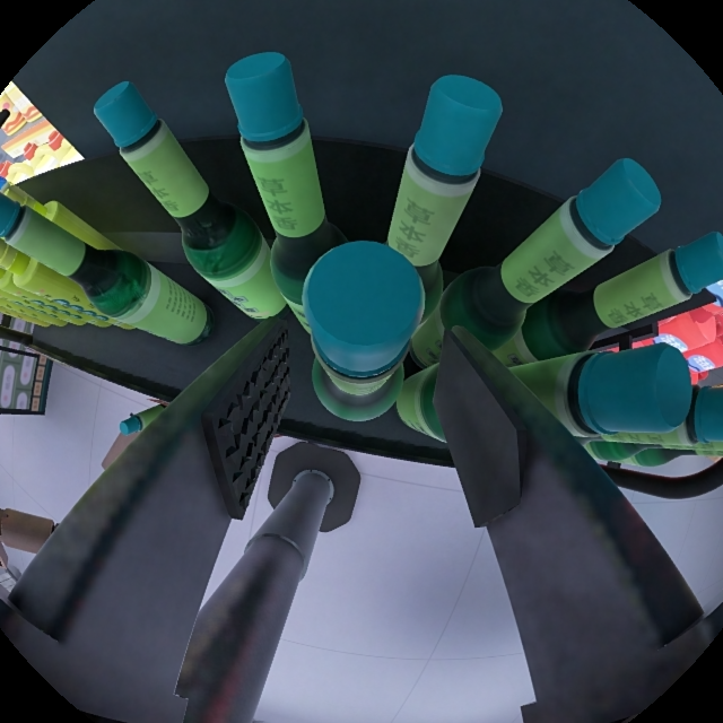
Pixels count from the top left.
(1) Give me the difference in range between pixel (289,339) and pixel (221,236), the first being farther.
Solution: 140 mm more distance.
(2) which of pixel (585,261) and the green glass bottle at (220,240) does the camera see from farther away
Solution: The green glass bottle at (220,240) is further.
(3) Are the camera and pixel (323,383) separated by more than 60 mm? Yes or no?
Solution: yes
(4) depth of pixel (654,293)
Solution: Depth: 81 mm.
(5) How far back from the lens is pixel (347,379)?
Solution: Estimated at 63 mm.
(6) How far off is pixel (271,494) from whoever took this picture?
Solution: 1438 mm, roughly.
